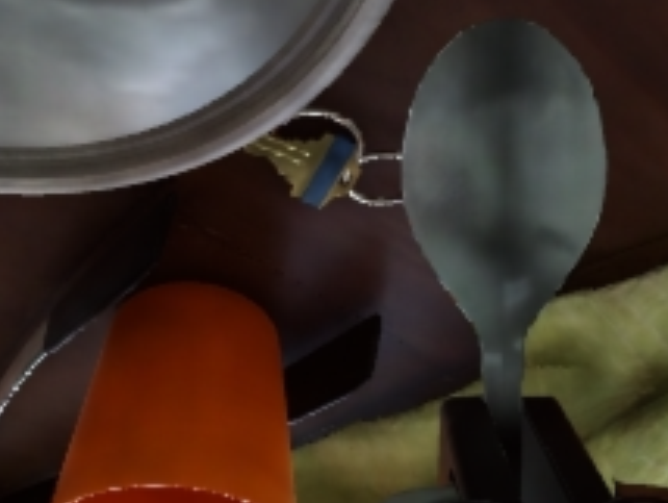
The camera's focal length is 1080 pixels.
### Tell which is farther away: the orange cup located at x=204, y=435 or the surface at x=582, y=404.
The surface at x=582, y=404.

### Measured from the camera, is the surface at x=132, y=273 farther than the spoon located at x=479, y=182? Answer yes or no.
Yes.

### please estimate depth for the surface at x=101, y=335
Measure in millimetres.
387 mm.

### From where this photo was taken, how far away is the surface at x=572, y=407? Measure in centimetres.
37.2 cm.

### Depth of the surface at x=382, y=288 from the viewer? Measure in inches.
14.4 in.

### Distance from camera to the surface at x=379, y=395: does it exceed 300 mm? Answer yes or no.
Yes.

